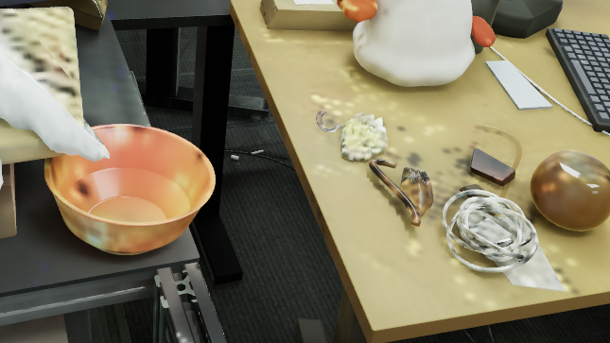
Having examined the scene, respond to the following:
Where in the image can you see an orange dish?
(159, 193)

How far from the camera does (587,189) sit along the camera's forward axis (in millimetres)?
975

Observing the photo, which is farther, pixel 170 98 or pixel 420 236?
pixel 170 98

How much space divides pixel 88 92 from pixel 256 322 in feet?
2.972

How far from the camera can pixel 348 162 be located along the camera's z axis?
1090 mm

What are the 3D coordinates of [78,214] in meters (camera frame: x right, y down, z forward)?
(-0.219, 0.042, 0.797)

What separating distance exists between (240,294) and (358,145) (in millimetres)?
870

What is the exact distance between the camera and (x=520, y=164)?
113.5 cm

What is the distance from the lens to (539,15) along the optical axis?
1.445 metres

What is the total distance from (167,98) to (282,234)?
2.025 ft

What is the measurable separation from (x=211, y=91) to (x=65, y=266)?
1.000m

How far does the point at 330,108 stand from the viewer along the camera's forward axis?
118.7 centimetres

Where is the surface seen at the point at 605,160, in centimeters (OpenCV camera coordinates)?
(46.1, -1.7, 117.2)

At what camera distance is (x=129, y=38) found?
2703 mm

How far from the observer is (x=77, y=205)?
2.840ft

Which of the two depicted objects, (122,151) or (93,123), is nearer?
(122,151)

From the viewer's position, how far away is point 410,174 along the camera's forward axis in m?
1.050

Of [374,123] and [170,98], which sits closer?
[374,123]
